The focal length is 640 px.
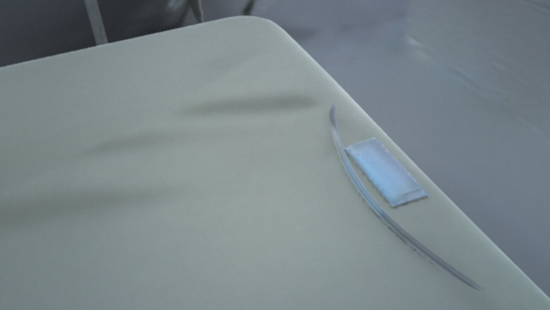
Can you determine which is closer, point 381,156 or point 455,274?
point 455,274

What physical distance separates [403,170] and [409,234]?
5.1 cm

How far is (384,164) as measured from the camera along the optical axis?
359 mm

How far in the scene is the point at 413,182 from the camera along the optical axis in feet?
1.127

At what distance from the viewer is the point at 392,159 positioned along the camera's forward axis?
14.23 inches

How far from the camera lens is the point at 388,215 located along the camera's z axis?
32.5cm

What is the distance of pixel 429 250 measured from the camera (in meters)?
0.303

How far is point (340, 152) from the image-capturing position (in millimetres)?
375

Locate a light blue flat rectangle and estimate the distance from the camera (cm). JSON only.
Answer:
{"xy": [396, 189], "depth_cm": 34.0}

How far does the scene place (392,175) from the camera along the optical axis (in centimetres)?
35.0

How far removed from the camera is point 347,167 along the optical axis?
1.190 ft

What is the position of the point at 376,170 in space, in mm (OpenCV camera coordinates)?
(57, 8, 355)

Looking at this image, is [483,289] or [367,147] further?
[367,147]

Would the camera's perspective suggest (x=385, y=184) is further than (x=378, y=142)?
No

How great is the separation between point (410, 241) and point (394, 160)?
64mm

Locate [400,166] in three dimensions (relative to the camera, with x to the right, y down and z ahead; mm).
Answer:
(71, 7, 356)

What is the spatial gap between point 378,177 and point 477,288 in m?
0.088
